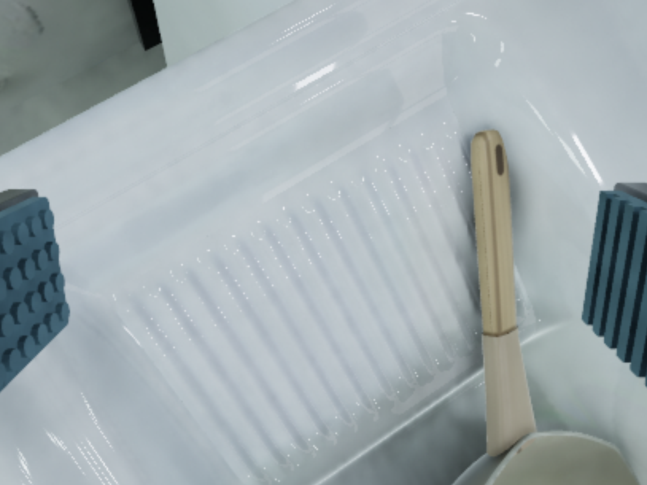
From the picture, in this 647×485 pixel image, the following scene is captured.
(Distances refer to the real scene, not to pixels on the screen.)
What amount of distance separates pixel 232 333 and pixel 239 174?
102 millimetres

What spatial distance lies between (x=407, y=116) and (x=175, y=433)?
24.8 cm

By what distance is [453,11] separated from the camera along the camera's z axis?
360mm

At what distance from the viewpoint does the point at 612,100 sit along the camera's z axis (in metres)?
0.372

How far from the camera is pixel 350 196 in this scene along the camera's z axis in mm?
385

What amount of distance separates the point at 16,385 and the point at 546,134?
333mm

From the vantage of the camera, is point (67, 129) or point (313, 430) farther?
point (313, 430)

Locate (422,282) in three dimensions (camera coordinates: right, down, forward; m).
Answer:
(0.069, 0.028, 0.414)

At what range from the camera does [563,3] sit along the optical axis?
1.214ft

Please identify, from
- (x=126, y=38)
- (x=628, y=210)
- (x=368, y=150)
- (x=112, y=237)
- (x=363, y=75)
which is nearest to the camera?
(x=628, y=210)

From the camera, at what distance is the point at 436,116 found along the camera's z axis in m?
0.393

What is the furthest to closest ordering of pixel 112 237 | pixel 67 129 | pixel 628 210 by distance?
pixel 112 237
pixel 67 129
pixel 628 210

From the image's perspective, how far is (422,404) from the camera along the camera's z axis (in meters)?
0.436

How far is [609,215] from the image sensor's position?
3.52 inches

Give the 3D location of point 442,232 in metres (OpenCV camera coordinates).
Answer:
(0.081, -0.006, 0.406)

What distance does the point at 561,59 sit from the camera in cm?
36.8

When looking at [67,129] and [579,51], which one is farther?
[579,51]

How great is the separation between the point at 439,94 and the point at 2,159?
25.6 centimetres

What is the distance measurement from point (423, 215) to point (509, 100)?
0.089 metres

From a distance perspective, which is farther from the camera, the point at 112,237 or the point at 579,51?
the point at 579,51

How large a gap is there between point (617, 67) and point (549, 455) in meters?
0.300

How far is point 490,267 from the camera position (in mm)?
396

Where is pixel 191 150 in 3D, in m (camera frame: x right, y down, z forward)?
(-0.071, -0.049, 0.325)
